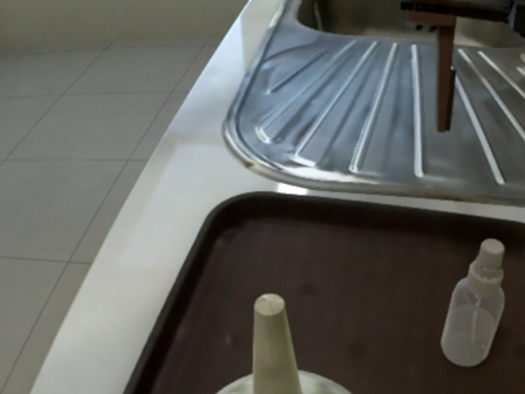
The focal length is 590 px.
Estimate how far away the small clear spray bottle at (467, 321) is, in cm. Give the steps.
Real size ≈ 3.3 cm
Edges: (447, 316), (495, 330)
Apparent size = √((495 − 447)² + (330 − 316)²) = 50 px
Distance from the camera = focal length × real size / apparent size = 590 × 3.3 / 50 = 38.9 cm
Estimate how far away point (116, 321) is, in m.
0.432
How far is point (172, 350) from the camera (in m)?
0.400
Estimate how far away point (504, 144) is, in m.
0.612
